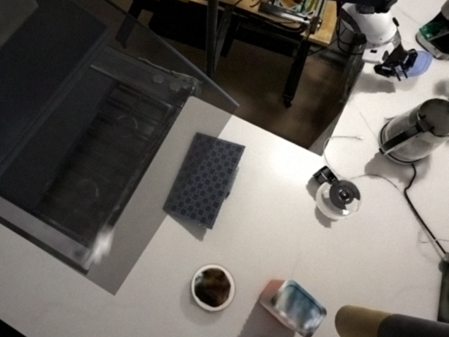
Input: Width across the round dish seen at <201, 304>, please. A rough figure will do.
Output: 0.14 m
